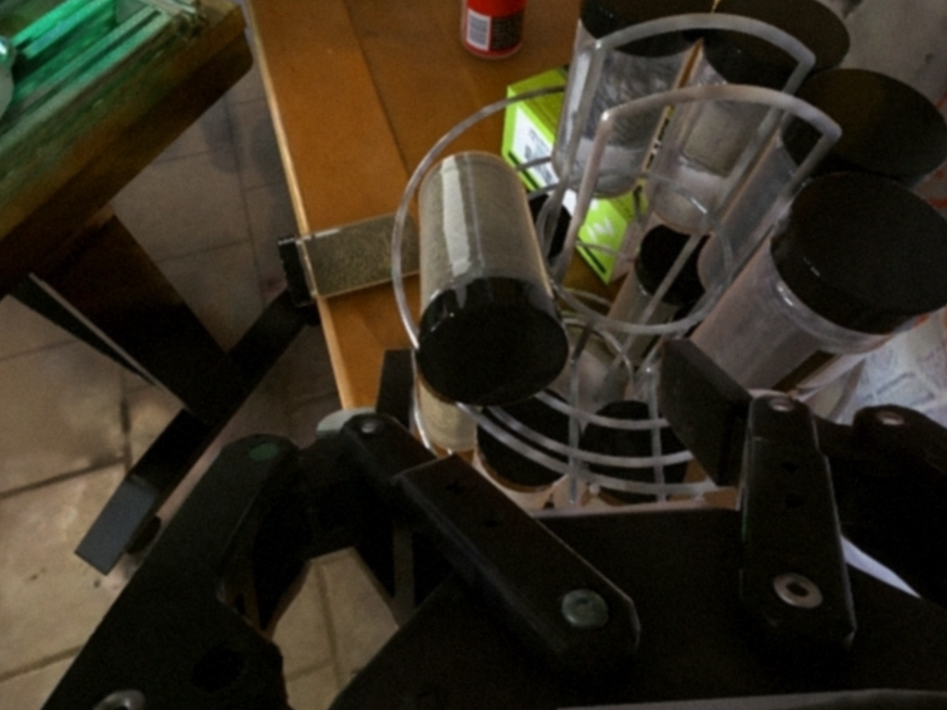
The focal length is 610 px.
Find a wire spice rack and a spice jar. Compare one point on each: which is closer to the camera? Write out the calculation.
Wire spice rack: at (585, 368), depth ≈ 38.4 cm
Spice jar: at (806, 323), depth ≈ 16.6 cm
Compare the depths: 16.6 < 38.4
Closer to the camera: spice jar
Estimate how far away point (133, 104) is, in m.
0.638
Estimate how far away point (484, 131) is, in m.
0.489
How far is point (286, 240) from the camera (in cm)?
37.9
